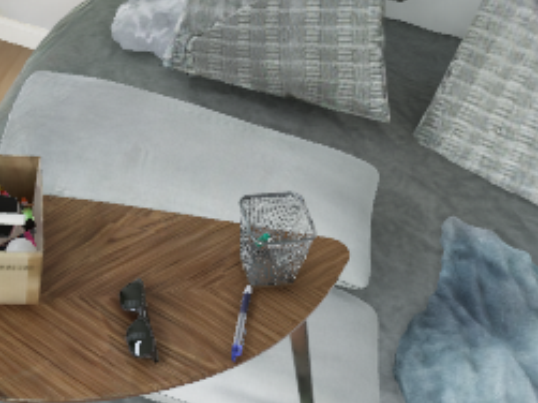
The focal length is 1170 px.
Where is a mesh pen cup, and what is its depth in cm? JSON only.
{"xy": [260, 275], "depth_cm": 169.1}
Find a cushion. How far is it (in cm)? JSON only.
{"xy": [296, 11], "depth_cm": 260.9}
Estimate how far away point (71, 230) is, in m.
1.780
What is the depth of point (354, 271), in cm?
219.9
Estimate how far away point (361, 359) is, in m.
2.110
